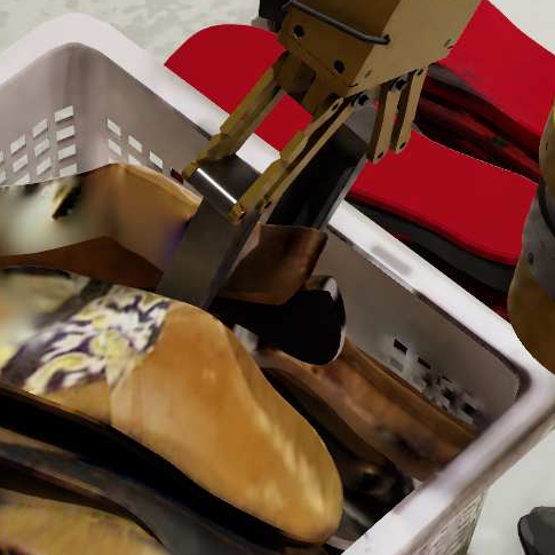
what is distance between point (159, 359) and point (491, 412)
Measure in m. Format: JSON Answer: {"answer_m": 0.21}
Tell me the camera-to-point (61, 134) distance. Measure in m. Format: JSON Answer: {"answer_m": 1.57}
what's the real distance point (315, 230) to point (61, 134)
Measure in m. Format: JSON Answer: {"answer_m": 0.37}
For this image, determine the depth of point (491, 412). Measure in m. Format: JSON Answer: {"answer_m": 1.34}
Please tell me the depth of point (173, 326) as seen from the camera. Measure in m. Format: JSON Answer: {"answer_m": 1.19}
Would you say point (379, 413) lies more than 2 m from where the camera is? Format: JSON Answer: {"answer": false}
